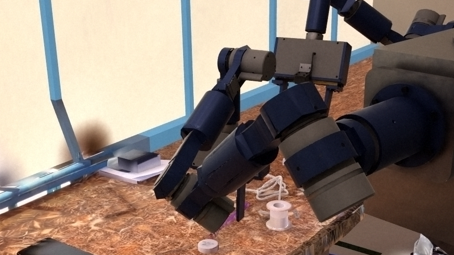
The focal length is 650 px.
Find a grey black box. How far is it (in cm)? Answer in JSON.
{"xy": [134, 164], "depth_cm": 156.6}
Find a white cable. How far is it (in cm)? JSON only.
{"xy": [280, 178], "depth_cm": 140.8}
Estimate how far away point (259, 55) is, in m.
1.14
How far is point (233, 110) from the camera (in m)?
1.11
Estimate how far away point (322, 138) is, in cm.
73.4
